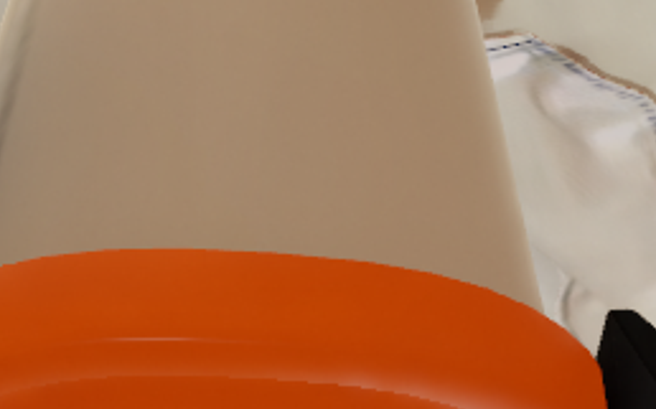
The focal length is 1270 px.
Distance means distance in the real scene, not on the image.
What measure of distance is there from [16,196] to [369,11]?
4.9cm

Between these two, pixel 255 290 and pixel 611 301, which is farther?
pixel 611 301

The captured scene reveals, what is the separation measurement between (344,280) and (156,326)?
0.063 ft

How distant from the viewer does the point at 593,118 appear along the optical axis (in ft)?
1.00

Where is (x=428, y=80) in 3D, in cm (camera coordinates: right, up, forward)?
(1.2, 1.5, 15.6)

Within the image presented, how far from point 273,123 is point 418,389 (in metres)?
0.04

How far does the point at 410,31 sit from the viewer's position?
0.16 metres

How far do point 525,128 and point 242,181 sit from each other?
17.9 cm

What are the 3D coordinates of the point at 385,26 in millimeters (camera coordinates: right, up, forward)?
(7, 22, 159)

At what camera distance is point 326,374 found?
0.12m

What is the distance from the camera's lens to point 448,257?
0.457 ft

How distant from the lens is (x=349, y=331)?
0.400 feet

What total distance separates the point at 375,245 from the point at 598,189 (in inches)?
7.93

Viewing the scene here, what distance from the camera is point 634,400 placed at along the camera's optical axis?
0.13 meters

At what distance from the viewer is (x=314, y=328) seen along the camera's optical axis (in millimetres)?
121

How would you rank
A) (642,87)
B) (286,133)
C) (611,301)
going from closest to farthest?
(286,133) → (642,87) → (611,301)

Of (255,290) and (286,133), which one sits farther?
(286,133)

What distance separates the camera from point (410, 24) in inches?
6.35

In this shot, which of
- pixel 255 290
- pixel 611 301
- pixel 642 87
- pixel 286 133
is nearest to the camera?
pixel 255 290

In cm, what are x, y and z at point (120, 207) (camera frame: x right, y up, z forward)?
(-2.2, 0.0, 13.5)

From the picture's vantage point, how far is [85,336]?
0.12m

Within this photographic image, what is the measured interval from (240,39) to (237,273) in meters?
0.04
